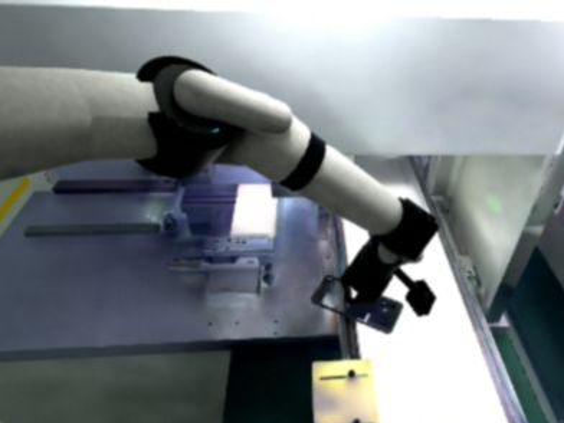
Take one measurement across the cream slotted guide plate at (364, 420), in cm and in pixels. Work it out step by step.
Actual size: about 9.8 cm
Opposite edges: (313, 415), (376, 406)
Size in pixels = sqrt((376 - 313)^2 + (415 - 406)^2) = 64 px
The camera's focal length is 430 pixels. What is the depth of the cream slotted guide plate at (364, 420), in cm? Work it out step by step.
Depth = focal length * actual size / size in pixels = 430 * 9.8 / 64 = 65.8 cm
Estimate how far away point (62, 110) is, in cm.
28.4
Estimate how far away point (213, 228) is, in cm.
95.1
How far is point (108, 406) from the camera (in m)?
0.992
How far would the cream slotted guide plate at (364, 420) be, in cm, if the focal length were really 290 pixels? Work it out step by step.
Depth = focal length * actual size / size in pixels = 290 * 9.8 / 64 = 44.4 cm
